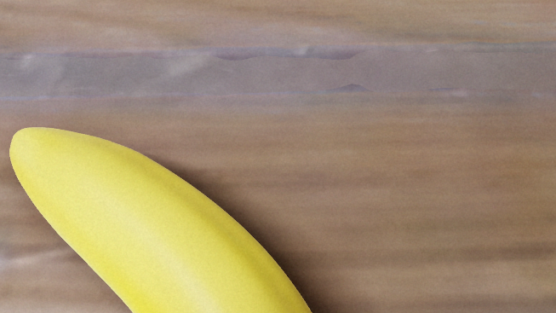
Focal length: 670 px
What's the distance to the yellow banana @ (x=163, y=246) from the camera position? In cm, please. Roughly 16.2 centimeters
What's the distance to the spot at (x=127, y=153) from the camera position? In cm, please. Roughly 18.6 centimeters
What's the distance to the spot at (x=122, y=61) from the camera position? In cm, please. Roughly 23.7 centimeters
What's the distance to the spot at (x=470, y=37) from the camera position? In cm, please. Roughly 24.4 centimeters
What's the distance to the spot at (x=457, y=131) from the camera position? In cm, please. Roughly 22.2 centimeters
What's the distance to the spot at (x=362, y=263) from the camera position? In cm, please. Roughly 19.7 centimeters
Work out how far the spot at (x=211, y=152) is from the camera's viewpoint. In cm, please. Roughly 21.7 centimeters
